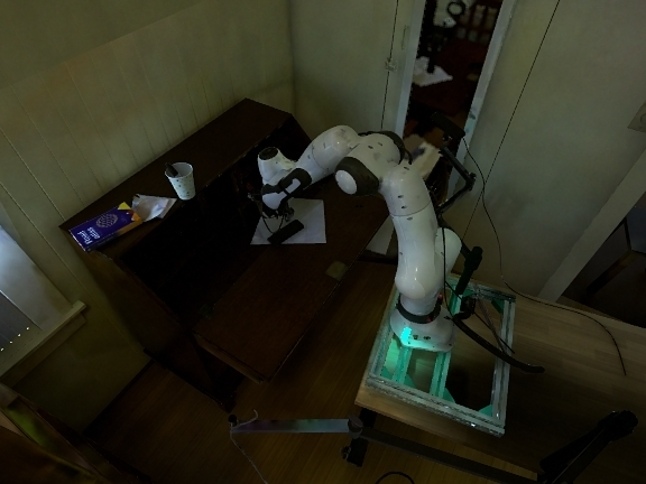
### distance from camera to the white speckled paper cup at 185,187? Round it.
The depth of the white speckled paper cup at 185,187 is 5 ft.

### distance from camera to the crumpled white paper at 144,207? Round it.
The depth of the crumpled white paper at 144,207 is 5 ft.

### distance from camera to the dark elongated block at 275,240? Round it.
The depth of the dark elongated block at 275,240 is 5 ft.

